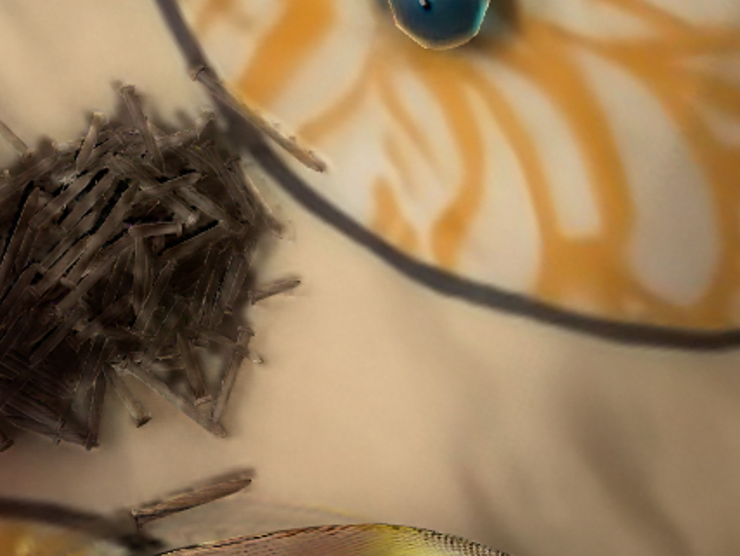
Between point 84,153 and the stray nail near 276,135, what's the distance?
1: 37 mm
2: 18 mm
1
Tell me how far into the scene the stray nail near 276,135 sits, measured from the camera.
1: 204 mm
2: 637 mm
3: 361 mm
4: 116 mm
3
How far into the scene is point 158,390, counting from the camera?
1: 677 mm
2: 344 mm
2
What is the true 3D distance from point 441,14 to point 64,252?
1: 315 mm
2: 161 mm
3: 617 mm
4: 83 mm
4
